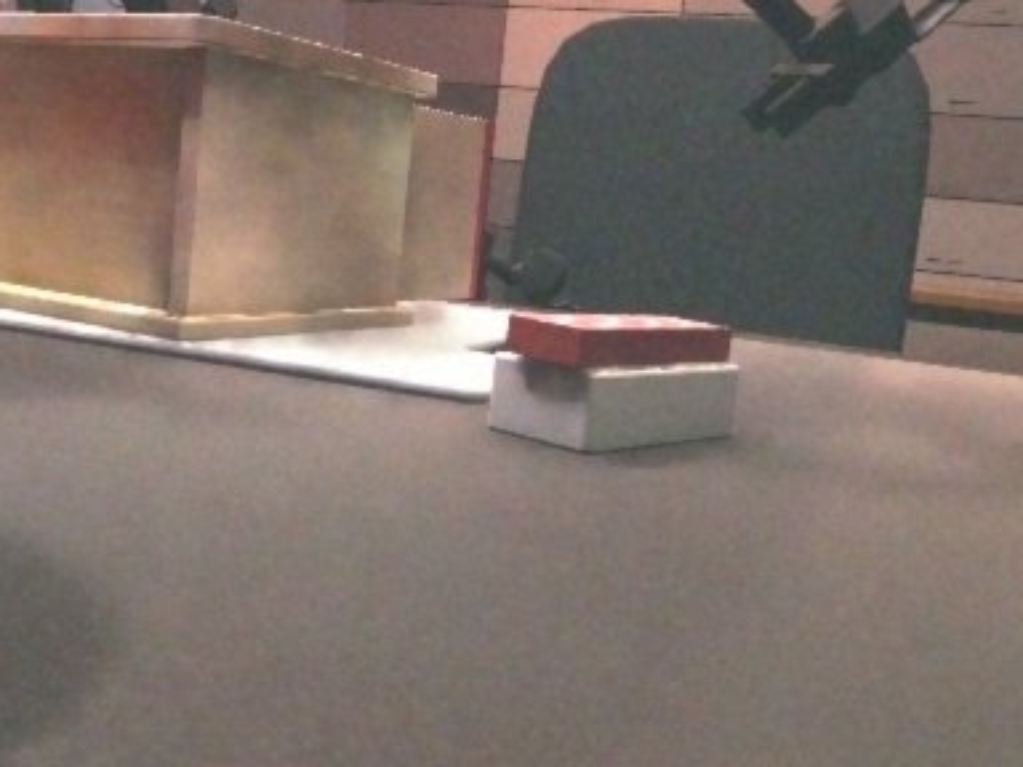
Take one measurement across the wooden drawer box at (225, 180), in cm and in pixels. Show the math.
Physical size: about 10.9 cm
Edges: (195, 340), (254, 26)
Apparent size = sqrt((254 - 195)^2 + (340 - 26)^2) = 319 px
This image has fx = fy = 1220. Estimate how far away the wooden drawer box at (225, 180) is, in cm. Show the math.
Distance from the camera = focal length * physical size / apparent size = 1220 * 10.9 / 319 = 41.7 cm
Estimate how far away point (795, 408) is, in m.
0.44
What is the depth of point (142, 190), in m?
0.44
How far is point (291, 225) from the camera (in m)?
0.47
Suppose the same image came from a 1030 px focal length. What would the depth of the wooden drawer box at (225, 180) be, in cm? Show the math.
Distance from the camera = focal length * physical size / apparent size = 1030 * 10.9 / 319 = 35.2 cm
